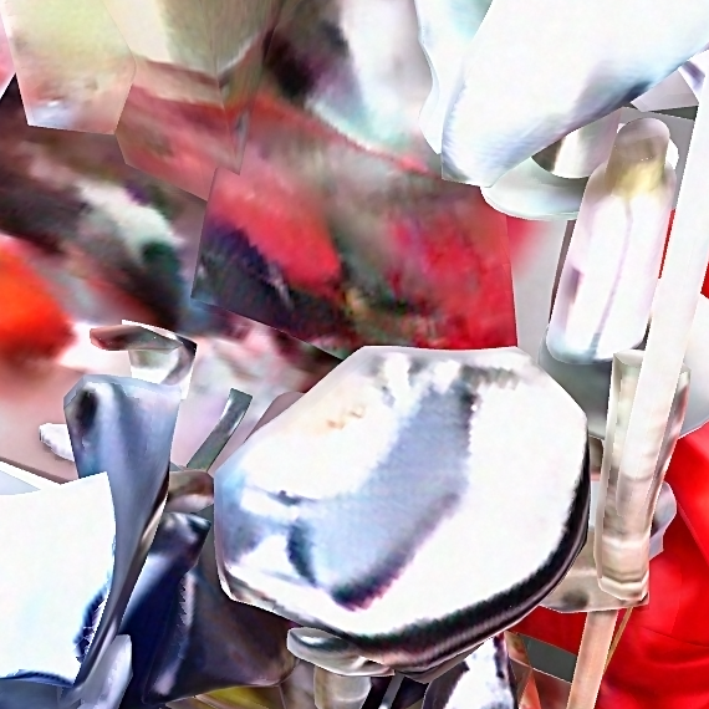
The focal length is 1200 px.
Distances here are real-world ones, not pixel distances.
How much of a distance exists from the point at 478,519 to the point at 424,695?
19.5cm

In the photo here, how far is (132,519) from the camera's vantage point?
55.1 centimetres

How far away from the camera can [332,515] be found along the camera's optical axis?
505mm

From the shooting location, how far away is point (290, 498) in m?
0.510

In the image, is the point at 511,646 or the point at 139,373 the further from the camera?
the point at 139,373

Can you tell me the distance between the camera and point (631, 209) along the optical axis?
52.5 centimetres

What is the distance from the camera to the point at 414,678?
49.1 centimetres

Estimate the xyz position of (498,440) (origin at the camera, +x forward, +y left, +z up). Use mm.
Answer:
(525, -62, -38)

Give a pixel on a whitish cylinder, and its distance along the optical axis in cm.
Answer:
[623, 251], 53.6 cm

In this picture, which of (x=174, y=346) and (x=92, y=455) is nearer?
(x=92, y=455)

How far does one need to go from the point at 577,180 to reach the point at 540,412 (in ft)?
0.668

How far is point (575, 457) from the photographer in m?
0.509

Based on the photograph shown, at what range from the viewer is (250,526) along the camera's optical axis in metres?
0.514

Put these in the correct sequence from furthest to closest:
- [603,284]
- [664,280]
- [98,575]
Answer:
[603,284] → [98,575] → [664,280]

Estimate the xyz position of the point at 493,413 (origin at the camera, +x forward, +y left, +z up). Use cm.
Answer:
(53.2, -6.1, -2.6)

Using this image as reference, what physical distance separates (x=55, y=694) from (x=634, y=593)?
273 millimetres

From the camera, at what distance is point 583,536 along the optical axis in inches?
19.88

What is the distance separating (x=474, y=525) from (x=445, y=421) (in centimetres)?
5.1
